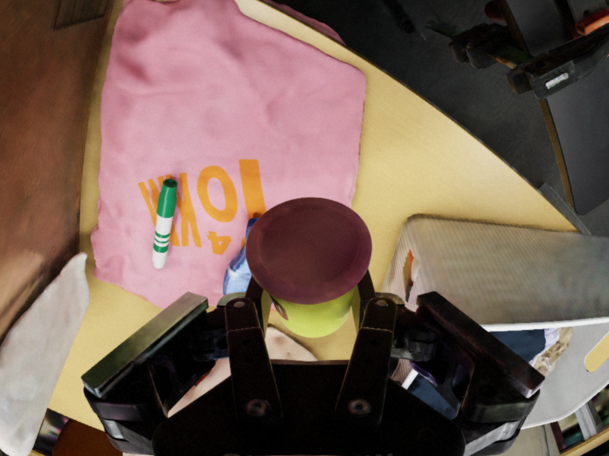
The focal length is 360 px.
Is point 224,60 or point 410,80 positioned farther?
point 410,80

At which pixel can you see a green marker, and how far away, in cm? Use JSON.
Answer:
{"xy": [165, 221], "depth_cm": 35.5}

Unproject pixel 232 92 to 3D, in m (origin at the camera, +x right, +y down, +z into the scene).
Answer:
(-0.061, -0.114, 0.284)

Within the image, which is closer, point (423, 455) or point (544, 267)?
point (423, 455)

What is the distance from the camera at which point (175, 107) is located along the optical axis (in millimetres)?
296

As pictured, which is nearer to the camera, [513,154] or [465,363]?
[465,363]

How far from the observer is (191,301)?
13.1 cm

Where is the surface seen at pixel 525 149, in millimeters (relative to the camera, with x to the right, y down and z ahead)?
(805, -285, 1122)

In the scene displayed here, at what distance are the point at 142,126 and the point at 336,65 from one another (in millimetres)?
182

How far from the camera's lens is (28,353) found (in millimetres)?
266

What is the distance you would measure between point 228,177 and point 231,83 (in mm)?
99

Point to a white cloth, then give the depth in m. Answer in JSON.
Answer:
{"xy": [42, 351], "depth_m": 0.293}

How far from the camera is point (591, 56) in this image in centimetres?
15.1

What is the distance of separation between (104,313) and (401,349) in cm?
52.6

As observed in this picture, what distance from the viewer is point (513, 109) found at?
103.2 cm

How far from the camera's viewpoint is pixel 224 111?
0.995ft

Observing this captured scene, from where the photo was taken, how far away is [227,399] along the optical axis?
9.3 centimetres

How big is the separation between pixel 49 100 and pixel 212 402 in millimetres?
255

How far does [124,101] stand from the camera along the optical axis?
0.929 ft
